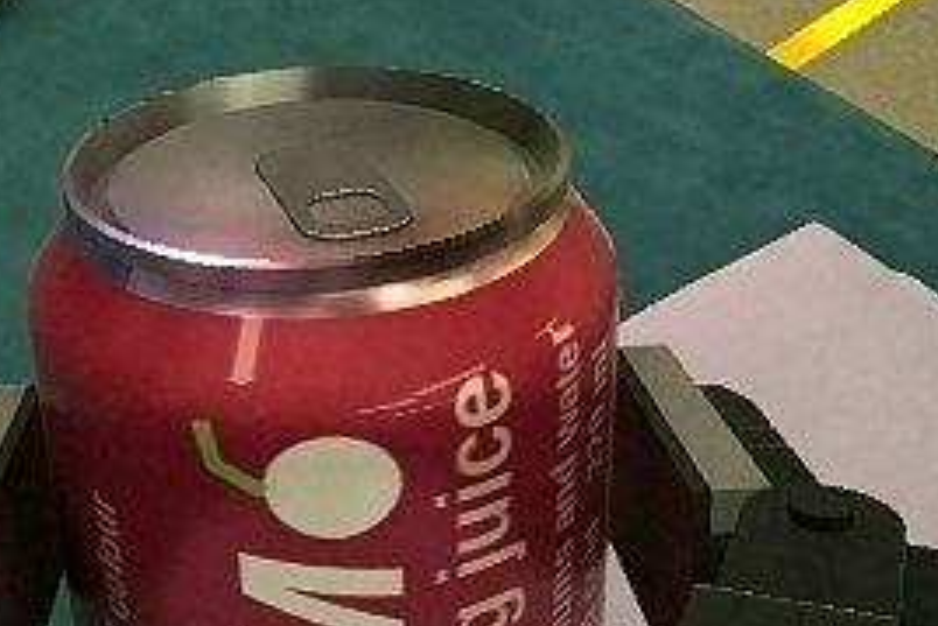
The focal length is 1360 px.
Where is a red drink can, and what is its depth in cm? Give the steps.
Location: (432, 498)
Edges: (42, 430), (615, 408)
Size in the image = sqrt((615 - 42)**2 + (430 - 408)**2) = 573 px
Actual size ~ 5.5 cm
Depth = focal length * actual size / size in the image = 1360 * 5.5 / 573 = 13.1 cm
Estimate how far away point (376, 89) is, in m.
0.155
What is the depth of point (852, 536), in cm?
10.3
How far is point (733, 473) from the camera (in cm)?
11.6
